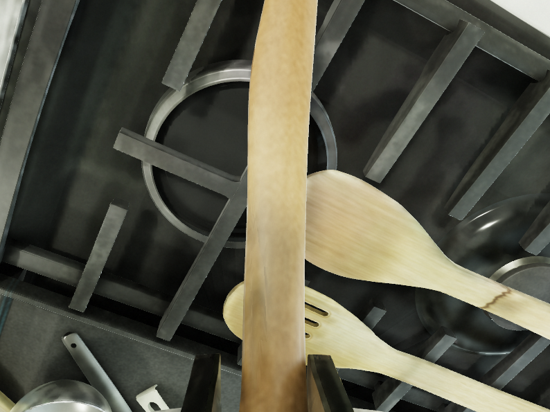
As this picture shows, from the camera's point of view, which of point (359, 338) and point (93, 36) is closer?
point (93, 36)

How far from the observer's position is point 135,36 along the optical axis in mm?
286

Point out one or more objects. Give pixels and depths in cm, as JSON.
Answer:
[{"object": "slotted wooden utensil", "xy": [340, 336], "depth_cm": 33.4}, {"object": "brown wooden spoon", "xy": [273, 130], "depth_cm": 15.8}, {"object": "small steel ladle", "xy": [88, 364], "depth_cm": 33.7}, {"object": "stovetop grate", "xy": [6, 166], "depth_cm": 26.1}]

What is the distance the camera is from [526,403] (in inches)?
14.87

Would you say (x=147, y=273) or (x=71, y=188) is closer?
(x=71, y=188)

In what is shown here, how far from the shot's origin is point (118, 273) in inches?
14.33

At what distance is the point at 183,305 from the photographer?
0.32 meters

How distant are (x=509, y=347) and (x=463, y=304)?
6.6 cm

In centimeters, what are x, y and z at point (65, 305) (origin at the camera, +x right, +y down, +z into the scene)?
(-13.8, 6.5, 32.0)

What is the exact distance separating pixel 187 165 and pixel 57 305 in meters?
0.14

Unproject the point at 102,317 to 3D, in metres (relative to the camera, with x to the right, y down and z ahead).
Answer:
(-0.116, 0.075, 0.328)

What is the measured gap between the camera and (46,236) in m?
0.34

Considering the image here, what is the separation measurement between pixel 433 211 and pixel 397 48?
119 millimetres

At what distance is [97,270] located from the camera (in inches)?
11.72

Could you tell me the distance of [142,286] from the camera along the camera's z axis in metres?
0.34

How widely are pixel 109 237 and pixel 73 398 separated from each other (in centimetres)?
11.2

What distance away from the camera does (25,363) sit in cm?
34.3

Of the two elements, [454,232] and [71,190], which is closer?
[71,190]
